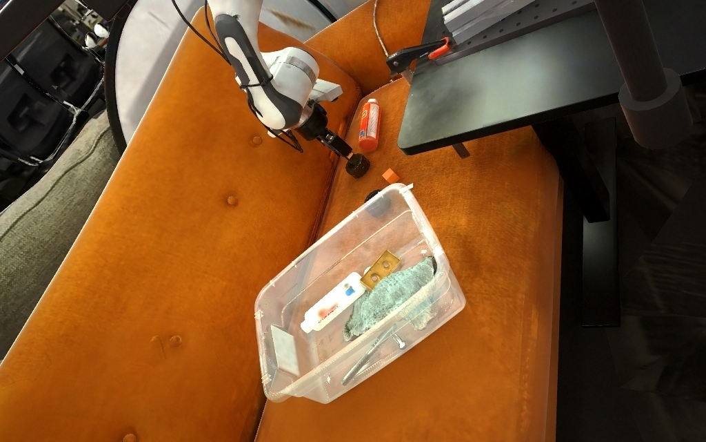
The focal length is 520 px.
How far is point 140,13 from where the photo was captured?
1428 millimetres

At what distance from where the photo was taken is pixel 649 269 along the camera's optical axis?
1206mm

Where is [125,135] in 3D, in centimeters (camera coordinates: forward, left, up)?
(133.6, 57.9, 21.9)

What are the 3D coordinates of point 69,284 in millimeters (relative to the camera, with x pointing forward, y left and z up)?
(1059, 573, -127)

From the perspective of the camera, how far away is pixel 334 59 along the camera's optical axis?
154.0 centimetres

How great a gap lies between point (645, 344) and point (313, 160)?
87.6 cm

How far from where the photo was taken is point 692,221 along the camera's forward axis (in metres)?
1.21

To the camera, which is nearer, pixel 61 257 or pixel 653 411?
pixel 653 411

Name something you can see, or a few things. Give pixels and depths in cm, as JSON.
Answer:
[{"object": "orange bottle", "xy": [368, 123], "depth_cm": 135.3}, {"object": "rectangular block", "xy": [382, 271], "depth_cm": 105.1}]

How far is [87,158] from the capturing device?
131.4 centimetres

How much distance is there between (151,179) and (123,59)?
399 millimetres

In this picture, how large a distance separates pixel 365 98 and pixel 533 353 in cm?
92.6

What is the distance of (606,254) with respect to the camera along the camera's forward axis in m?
1.22

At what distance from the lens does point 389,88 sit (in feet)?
4.84

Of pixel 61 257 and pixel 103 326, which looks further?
pixel 61 257

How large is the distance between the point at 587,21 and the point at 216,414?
3.103 feet

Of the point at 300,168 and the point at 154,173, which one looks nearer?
the point at 154,173

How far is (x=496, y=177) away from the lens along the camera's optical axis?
105.5 cm
